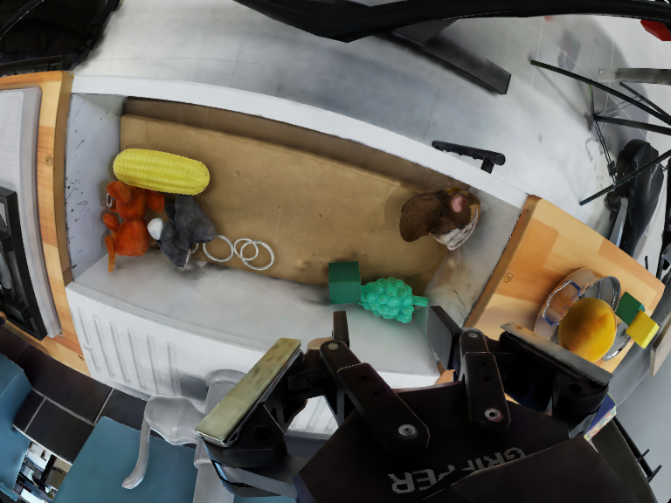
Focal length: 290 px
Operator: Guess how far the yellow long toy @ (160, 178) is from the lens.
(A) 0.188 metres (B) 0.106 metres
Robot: A
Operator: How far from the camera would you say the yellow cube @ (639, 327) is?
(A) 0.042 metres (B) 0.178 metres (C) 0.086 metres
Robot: B
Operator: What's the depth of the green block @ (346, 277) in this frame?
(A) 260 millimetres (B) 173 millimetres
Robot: A
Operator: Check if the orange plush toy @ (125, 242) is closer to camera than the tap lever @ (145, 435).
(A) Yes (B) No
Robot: B
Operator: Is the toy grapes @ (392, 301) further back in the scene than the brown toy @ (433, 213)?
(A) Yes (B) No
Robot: A
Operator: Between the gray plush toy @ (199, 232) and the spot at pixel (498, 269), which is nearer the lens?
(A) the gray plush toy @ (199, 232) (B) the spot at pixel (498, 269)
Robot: B
